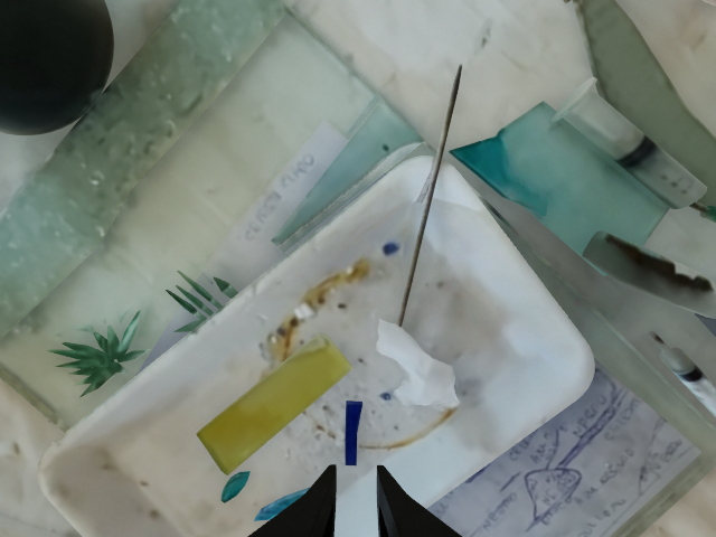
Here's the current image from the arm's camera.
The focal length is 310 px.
How far do I need to slide sideways to line up with the skewer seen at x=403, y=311? Answer in mm. Just the number. Count right as positive. Answer: 25
Operator question: is the yellow strip seen at x=324, y=364 on the right of the gripper? Answer: no
In the image from the wrist camera, what shift lines the gripper up on the white tissue? Answer in mm. Just the number. Positive means right and up. Answer: 22, 47
Determine whether the gripper is lined up with the spot at pixel x=377, y=386 to a tolerance of 50 mm. Answer: yes
